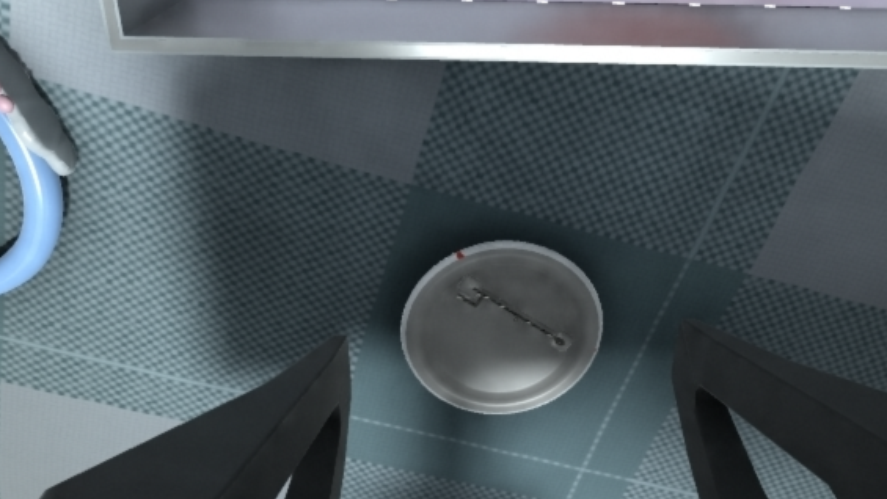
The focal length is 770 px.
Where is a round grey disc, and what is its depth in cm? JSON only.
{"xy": [493, 316], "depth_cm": 16.4}
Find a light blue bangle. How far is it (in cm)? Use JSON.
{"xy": [13, 110], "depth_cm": 13.5}
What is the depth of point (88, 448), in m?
0.187
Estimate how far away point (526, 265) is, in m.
0.157
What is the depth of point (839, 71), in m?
0.142
